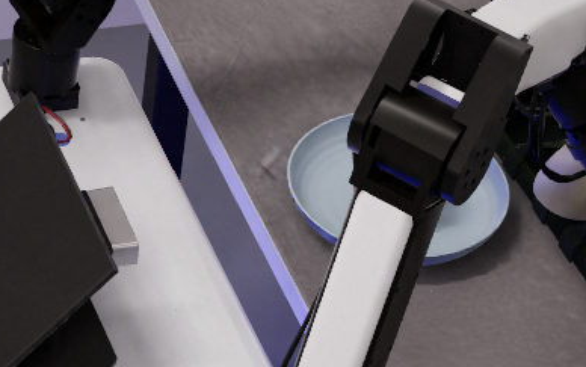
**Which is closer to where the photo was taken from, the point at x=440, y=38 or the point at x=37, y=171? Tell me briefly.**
The point at x=440, y=38.

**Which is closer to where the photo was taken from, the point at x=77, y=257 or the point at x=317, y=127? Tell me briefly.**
The point at x=77, y=257.

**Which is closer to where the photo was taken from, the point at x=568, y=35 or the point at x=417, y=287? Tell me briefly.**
The point at x=568, y=35.

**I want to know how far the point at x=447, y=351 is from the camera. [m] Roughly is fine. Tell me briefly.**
Close to 2.2 m.

